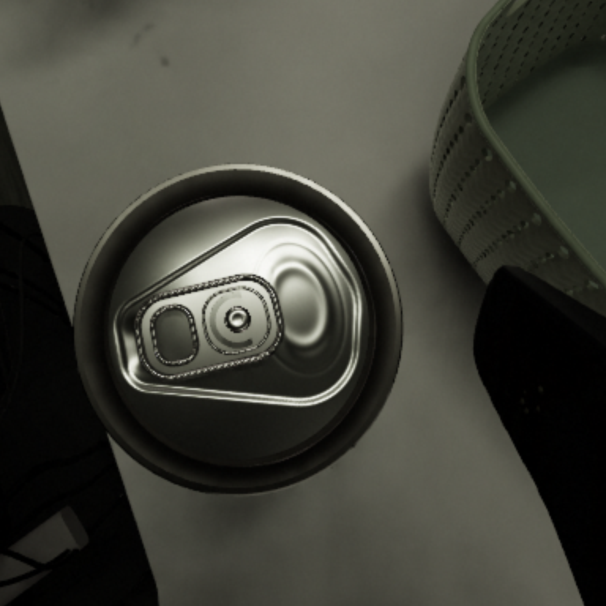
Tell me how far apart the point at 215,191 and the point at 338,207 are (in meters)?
0.02

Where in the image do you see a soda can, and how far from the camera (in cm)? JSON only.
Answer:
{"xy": [221, 273], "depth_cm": 9.8}

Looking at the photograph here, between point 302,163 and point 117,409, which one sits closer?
point 117,409

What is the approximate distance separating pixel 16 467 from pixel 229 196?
77.7 centimetres

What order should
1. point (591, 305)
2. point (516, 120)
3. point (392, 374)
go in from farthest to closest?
point (516, 120)
point (591, 305)
point (392, 374)

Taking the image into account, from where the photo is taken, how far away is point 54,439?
2.487 ft

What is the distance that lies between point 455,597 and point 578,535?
0.16 m

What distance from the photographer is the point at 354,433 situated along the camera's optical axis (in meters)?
0.09

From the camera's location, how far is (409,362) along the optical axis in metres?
0.24

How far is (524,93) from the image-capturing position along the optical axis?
260 millimetres

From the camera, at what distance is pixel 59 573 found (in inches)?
29.15

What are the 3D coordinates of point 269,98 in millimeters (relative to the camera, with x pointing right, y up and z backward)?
(-16, 93, -254)

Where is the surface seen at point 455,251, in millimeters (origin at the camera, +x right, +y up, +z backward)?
(64, 23, -252)

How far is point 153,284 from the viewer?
0.320 ft

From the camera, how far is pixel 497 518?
0.787ft

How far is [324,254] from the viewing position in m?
0.10

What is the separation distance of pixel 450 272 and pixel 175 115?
0.14 m

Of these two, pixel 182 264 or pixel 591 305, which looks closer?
pixel 182 264
